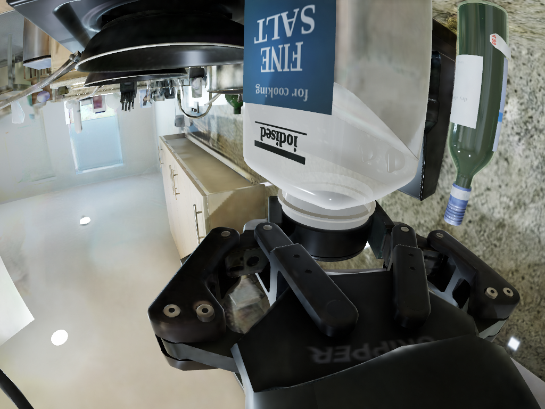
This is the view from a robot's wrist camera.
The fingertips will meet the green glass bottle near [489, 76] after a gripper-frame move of 22.2 centimetres to the right, 11.8 centimetres up and 11.1 centimetres forward.
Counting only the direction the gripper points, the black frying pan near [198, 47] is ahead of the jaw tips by 34.5 centimetres.
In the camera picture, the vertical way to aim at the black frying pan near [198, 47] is up.
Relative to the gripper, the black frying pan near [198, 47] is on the left.
